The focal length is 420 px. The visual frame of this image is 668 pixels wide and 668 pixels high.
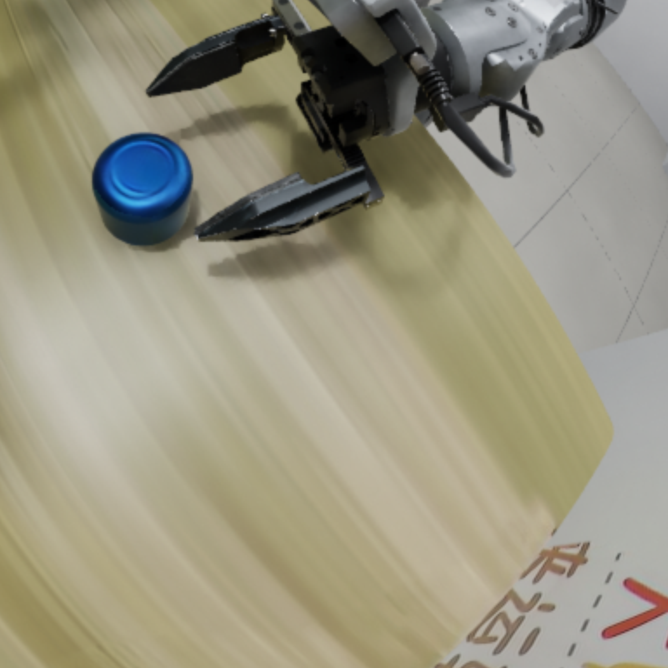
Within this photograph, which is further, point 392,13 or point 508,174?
point 508,174

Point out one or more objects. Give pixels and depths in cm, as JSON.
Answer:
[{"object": "blue cylinder", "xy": [155, 235], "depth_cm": 19.6}]

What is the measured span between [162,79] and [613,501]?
0.428 m

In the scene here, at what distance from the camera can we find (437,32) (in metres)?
0.161

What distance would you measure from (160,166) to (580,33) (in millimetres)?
268

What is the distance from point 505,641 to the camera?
0.228 metres

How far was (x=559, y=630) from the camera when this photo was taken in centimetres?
20.4

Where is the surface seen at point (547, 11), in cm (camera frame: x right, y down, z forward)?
(12.4, -16.6, 16.3)

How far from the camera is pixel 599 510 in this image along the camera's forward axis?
0.286m

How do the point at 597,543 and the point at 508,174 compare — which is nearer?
the point at 508,174

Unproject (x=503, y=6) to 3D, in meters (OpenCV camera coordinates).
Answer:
(0.092, -0.159, 0.157)

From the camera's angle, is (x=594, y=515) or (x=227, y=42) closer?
(x=227, y=42)

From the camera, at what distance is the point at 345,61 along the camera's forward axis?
15.1 cm

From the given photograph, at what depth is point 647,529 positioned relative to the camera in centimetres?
22.9

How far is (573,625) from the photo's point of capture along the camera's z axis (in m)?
0.201

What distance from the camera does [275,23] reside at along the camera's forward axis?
167 millimetres

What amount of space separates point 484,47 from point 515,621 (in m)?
0.354

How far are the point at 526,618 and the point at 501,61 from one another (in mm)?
344
